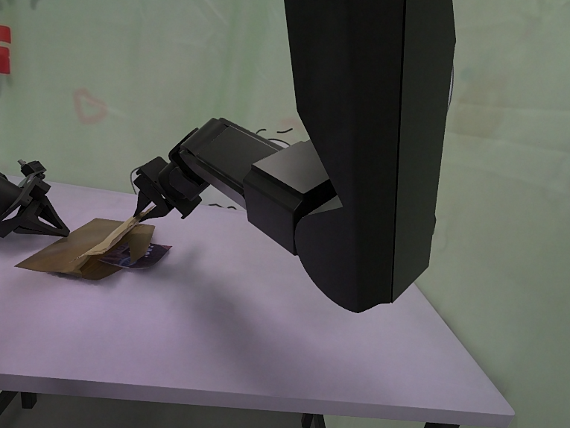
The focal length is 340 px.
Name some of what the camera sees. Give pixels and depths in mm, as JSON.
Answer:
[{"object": "cream letter paper", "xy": [130, 224], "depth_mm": 572}]

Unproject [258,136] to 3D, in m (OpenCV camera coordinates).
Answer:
(-0.033, -0.095, 0.422)

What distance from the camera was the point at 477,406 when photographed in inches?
17.74

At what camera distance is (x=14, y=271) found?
1.710 feet

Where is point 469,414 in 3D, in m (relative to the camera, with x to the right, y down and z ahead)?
(0.236, 0.257, 0.440)

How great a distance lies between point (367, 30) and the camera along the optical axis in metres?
0.185

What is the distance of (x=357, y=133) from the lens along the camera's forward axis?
217mm

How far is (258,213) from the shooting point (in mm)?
365

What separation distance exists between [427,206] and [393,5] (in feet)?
0.512

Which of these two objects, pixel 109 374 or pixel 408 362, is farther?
pixel 408 362

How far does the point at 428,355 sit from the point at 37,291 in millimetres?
585

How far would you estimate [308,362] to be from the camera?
46.4 centimetres

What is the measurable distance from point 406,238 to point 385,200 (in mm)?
50

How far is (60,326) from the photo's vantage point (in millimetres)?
439

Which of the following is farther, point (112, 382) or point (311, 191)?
point (112, 382)

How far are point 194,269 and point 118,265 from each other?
0.412ft

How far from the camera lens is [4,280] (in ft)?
1.634
